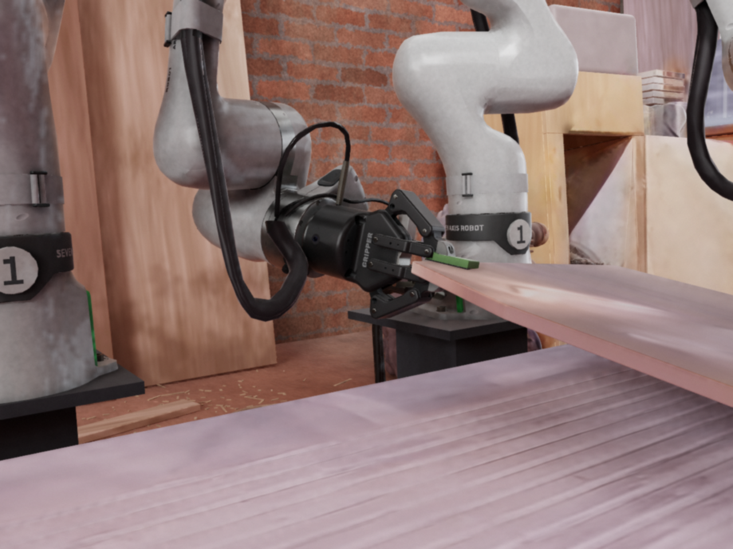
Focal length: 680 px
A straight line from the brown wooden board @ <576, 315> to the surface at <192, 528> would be 291 mm long.
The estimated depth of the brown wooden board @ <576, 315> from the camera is 487 mm.
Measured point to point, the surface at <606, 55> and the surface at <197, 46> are 1771 mm apart.
